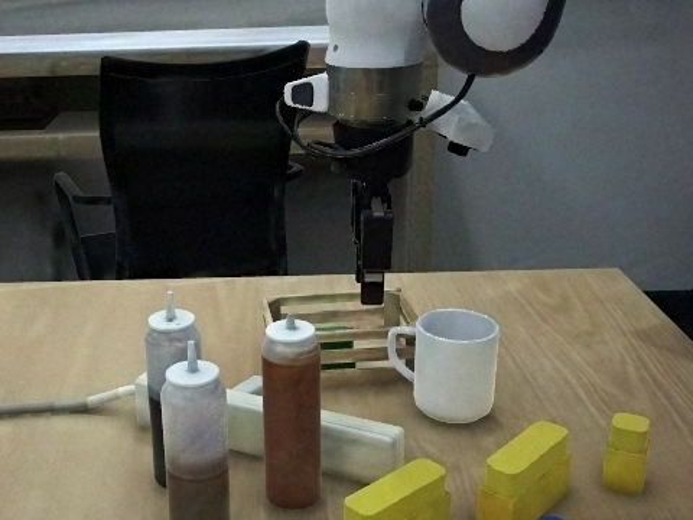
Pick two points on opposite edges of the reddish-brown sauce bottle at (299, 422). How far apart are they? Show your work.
Physical size ≈ 4.7 cm
Edges: (263, 423), (320, 422)
Size in pixels = sqrt((320 - 263)^2 + (423 - 422)^2) = 57 px
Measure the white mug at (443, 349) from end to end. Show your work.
Physical size ≈ 11.1 cm
Edges: (443, 309), (443, 421)
Size in pixels = 421 - 309 = 112 px
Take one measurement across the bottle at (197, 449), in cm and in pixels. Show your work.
Physical size ≈ 4.7 cm
Edges: (164, 451), (227, 448)
Size in pixels = sqrt((227 - 164)^2 + (451 - 448)^2) = 63 px
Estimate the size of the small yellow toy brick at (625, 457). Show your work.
Physical size ≈ 6.6 cm
Edges: (621, 492), (632, 414)
Size in pixels = sqrt((632 - 621)^2 + (492 - 414)^2) = 79 px
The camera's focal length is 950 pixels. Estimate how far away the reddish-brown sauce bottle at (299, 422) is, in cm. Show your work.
Distance = focal length * physical size / size in pixels = 950 * 4.7 / 57 = 78.3 cm
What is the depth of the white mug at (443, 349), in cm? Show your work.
Distance = focal length * physical size / size in pixels = 950 * 11.1 / 112 = 94.2 cm
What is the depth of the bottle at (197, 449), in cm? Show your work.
Distance = focal length * physical size / size in pixels = 950 * 4.7 / 63 = 70.9 cm
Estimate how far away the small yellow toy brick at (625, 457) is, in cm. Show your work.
Distance = focal length * physical size / size in pixels = 950 * 6.6 / 79 = 79.4 cm
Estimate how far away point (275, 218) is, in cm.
206.9
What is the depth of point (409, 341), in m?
0.985
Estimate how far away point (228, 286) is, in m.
1.262
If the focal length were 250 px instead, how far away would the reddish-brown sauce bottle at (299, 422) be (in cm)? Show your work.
Distance = focal length * physical size / size in pixels = 250 * 4.7 / 57 = 20.6 cm
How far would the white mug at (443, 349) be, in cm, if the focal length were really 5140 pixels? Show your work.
Distance = focal length * physical size / size in pixels = 5140 * 11.1 / 112 = 509.4 cm
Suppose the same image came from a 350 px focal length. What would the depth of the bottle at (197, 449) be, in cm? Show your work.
Distance = focal length * physical size / size in pixels = 350 * 4.7 / 63 = 26.1 cm
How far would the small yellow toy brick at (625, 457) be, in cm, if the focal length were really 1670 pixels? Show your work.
Distance = focal length * physical size / size in pixels = 1670 * 6.6 / 79 = 139.5 cm
